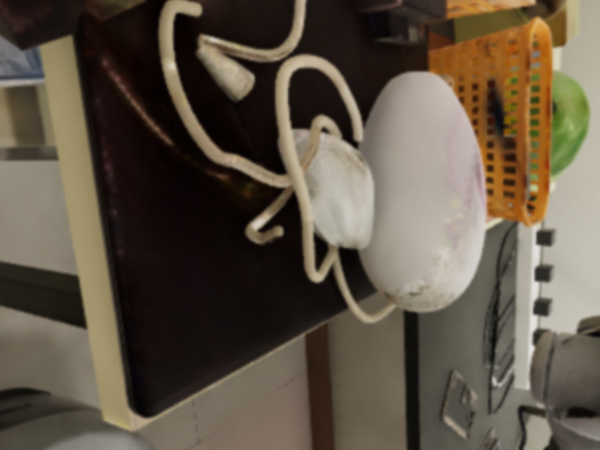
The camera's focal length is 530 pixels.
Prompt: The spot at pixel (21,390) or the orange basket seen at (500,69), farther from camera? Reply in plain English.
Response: That's the spot at pixel (21,390).

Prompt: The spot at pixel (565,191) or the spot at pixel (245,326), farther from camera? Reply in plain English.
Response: That's the spot at pixel (565,191).

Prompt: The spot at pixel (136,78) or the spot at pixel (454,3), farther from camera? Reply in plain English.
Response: That's the spot at pixel (454,3).

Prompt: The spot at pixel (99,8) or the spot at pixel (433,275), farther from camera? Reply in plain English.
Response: That's the spot at pixel (433,275).

